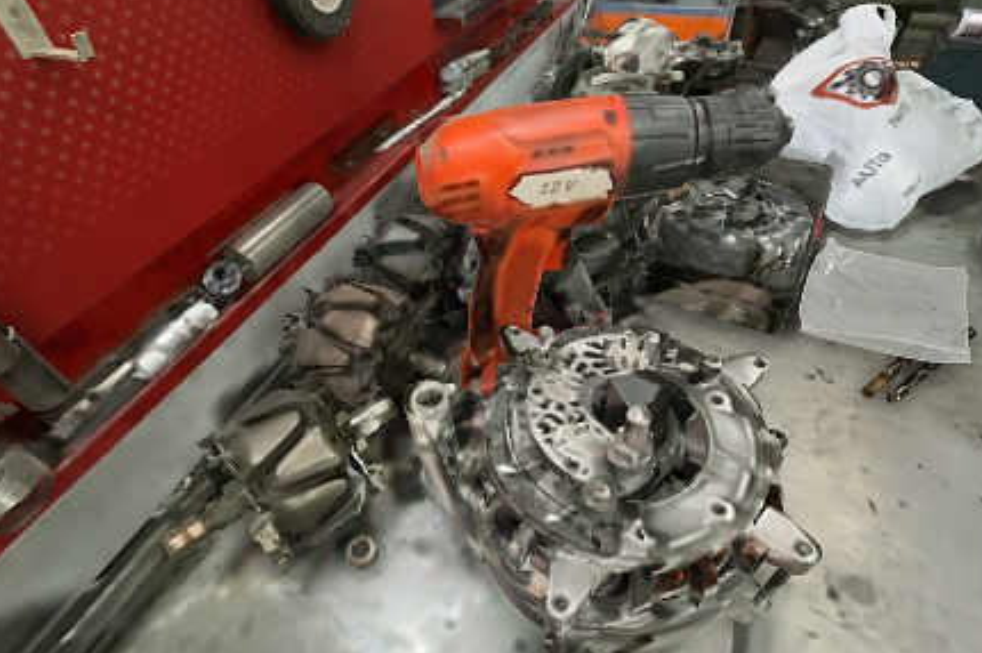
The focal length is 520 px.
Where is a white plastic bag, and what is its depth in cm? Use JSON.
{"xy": [848, 87], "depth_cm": 50.5}
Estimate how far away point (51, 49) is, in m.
0.199
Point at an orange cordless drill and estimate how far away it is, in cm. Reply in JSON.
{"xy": [551, 158], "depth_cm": 22.1}
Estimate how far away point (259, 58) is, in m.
0.295
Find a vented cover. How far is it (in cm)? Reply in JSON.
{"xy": [734, 208], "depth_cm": 40.7}
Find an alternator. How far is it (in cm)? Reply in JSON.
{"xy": [670, 517], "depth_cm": 18.5}
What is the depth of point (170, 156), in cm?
26.0
